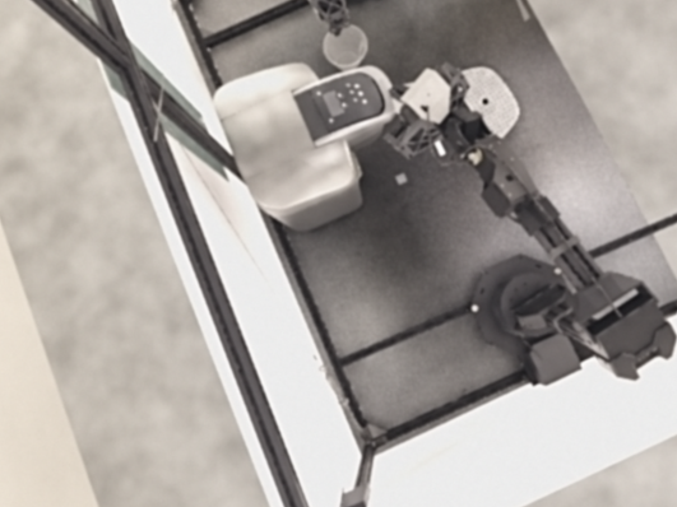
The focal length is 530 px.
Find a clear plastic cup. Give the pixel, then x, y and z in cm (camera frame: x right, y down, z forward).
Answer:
[347, 59], at (2.1, -45.5, 124.8)

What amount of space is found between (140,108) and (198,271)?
7.50 inches

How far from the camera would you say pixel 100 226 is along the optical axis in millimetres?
2061

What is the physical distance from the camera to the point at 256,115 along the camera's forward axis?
904 mm

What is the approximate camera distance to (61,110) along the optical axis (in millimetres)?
2133

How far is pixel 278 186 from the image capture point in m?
0.89

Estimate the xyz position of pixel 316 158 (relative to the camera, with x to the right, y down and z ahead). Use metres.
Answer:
(-0.036, -0.159, 0.895)

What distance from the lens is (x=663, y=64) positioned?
190.3cm

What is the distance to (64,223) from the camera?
2077 millimetres

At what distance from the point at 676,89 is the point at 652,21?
0.906 ft

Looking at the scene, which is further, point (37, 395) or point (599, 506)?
point (37, 395)

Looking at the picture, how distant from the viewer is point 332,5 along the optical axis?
1069 millimetres

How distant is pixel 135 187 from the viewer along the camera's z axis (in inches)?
81.25

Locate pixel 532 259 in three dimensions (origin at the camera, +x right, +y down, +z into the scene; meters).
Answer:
(0.410, 0.012, 1.115)

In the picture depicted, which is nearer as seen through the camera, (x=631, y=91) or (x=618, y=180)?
(x=618, y=180)

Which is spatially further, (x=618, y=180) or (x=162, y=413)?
(x=162, y=413)

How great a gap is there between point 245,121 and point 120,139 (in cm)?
138.9

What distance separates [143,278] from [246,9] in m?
1.11
